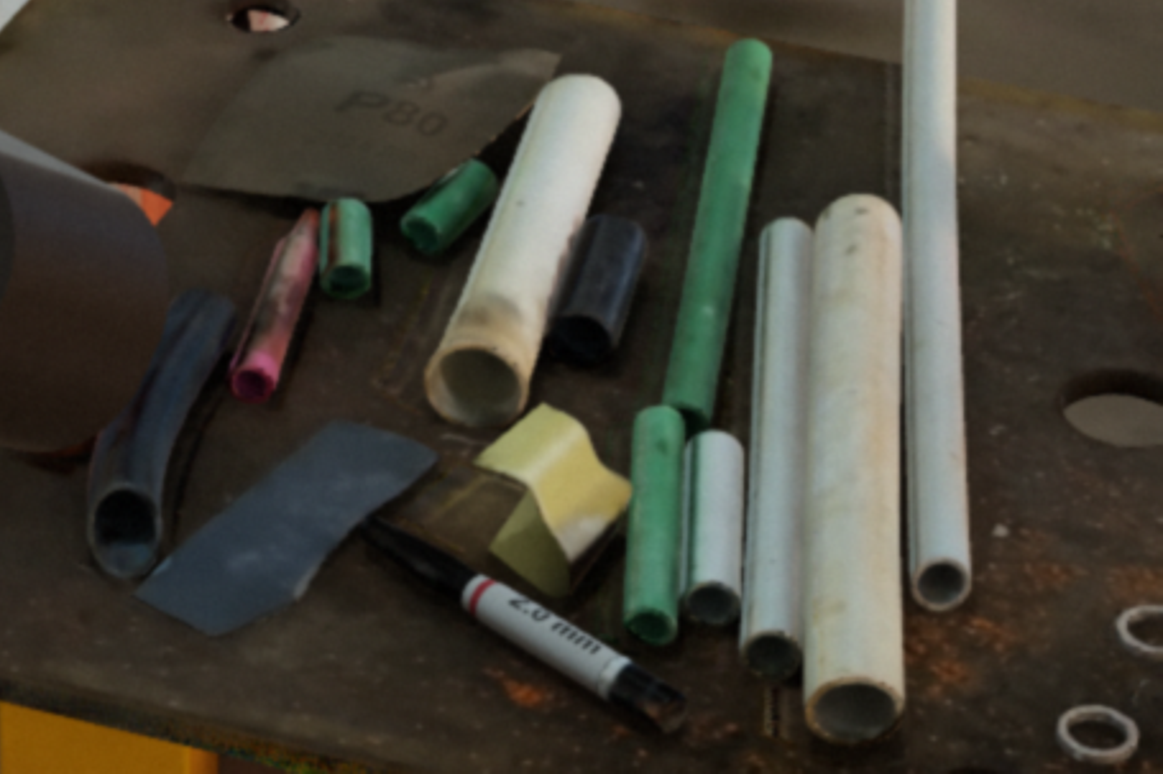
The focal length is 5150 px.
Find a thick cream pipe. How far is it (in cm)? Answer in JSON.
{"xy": [844, 297], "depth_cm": 190.0}
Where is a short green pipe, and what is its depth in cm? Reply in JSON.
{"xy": [663, 547], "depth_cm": 178.7}
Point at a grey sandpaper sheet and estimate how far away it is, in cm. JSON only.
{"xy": [366, 100], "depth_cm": 203.1}
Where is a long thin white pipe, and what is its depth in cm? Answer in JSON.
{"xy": [929, 169], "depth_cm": 199.9}
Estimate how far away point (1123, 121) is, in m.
2.077
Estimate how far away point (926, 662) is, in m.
1.767
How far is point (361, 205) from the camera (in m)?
1.971
